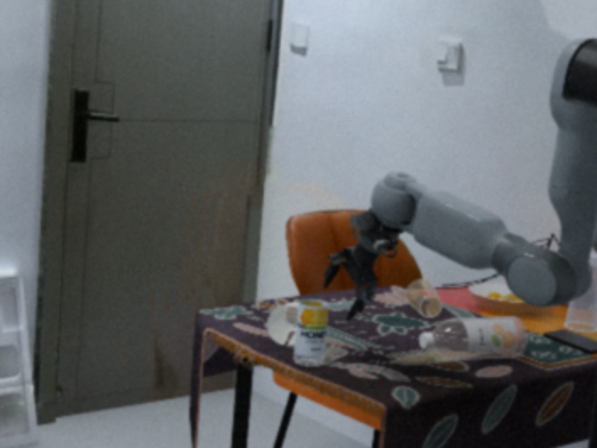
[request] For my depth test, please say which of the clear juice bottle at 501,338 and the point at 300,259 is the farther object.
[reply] the point at 300,259
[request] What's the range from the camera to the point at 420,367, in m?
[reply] 2.51 m
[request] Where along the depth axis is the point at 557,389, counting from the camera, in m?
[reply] 2.56 m
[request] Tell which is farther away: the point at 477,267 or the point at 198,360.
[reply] the point at 198,360
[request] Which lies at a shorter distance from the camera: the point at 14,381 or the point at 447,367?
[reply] the point at 447,367
